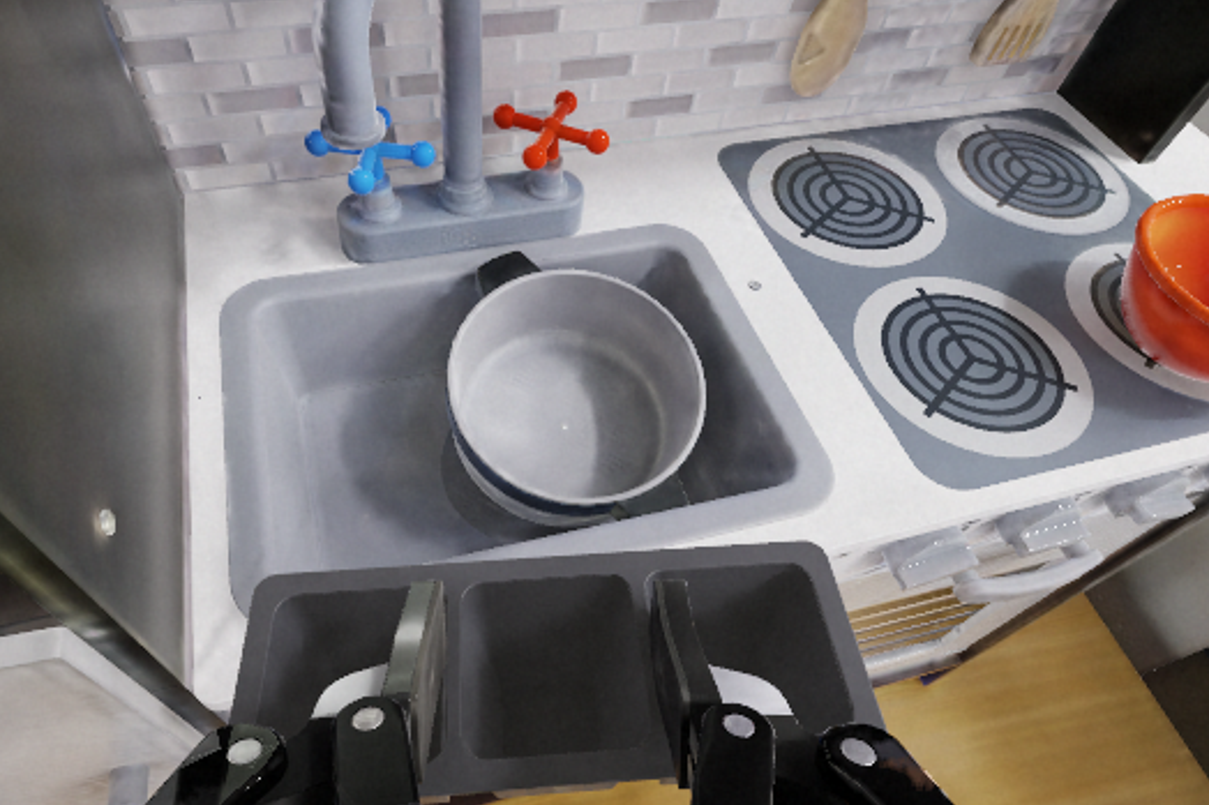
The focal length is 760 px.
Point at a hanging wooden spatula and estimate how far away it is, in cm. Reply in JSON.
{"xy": [1020, 40], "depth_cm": 47.8}
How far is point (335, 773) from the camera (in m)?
0.114
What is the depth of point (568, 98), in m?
0.383
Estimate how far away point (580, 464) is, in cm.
40.2
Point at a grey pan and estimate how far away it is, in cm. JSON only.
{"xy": [527, 418], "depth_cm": 40.9}
